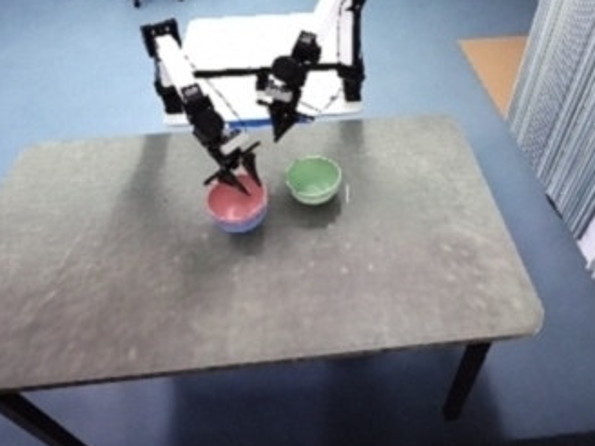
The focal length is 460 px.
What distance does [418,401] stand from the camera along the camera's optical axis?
1626 mm

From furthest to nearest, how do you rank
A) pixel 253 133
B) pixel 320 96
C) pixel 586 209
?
pixel 586 209
pixel 320 96
pixel 253 133

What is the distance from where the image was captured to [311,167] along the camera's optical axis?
1.27 metres

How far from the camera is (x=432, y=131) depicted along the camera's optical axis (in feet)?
4.55

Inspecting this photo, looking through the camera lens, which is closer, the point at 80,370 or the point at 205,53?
the point at 80,370

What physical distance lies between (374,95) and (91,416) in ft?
7.07

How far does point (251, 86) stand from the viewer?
1615 millimetres

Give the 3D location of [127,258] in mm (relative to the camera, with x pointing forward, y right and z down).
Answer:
(1180, -401, 74)

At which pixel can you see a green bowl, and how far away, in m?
(327, 178), 1.264 m

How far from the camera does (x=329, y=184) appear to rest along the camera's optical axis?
4.129ft

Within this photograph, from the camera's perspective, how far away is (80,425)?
5.620ft

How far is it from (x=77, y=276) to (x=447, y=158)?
3.337 ft

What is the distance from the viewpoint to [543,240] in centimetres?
198.2

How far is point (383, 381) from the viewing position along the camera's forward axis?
1.68 meters

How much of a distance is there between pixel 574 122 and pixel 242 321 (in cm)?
163.1

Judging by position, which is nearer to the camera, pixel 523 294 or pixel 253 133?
pixel 523 294

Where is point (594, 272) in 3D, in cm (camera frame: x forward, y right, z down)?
(182.4, 124.5, 20.0)

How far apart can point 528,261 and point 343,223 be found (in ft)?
3.81
